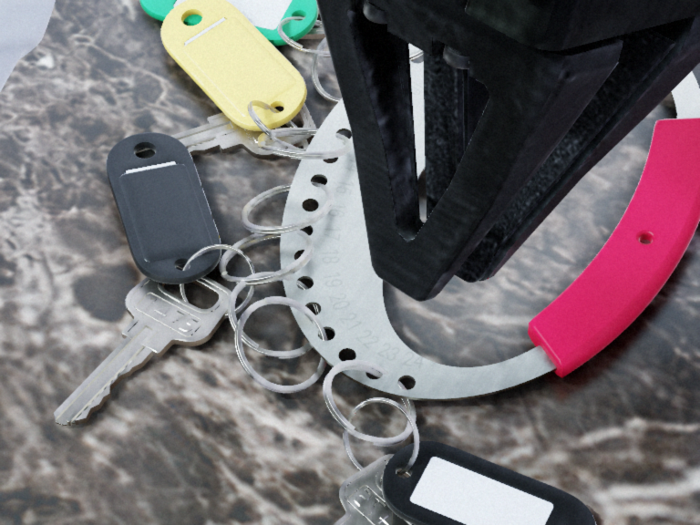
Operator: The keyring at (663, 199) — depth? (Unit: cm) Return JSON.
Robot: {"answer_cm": 58.6}
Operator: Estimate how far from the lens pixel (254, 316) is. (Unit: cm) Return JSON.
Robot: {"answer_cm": 57.8}
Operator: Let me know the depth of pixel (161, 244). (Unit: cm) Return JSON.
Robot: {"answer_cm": 58.3}
